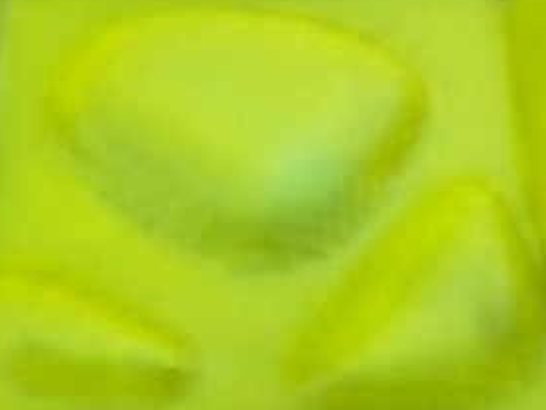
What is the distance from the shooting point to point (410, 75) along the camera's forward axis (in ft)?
0.282

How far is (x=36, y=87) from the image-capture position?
8.6 cm

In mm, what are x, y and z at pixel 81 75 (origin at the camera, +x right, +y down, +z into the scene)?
(-14, -9, 84)

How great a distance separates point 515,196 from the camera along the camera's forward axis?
0.082m

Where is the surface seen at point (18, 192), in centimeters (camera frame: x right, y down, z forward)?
(-1.8, -0.1, 8.1)

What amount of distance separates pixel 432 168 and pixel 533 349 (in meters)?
0.016

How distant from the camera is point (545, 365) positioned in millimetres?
74

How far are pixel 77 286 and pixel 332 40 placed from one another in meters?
0.027

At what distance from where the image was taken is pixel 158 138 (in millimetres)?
80

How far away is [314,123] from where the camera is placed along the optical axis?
3.19 inches

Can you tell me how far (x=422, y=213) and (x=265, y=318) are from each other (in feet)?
0.045

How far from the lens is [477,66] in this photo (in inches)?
3.48

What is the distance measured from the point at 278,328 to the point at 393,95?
0.020 m

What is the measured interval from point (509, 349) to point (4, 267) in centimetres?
3.4

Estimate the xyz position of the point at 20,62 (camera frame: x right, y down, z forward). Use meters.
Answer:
(-0.019, -0.011, 0.088)

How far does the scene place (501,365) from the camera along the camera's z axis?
2.87 inches

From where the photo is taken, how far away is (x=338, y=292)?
0.077 meters

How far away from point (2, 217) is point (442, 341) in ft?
0.103
